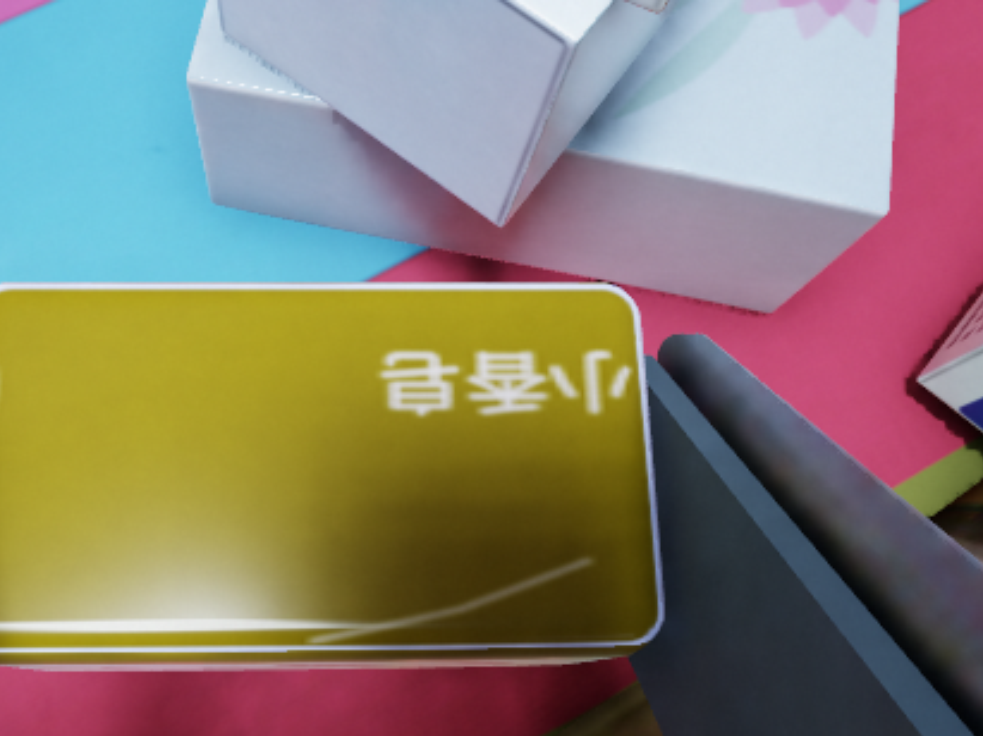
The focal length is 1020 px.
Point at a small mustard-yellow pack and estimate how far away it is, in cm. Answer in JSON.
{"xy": [405, 426], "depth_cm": 6.7}
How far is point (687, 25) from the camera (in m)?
0.124
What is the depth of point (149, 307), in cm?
6.8
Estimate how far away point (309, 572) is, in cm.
6.4
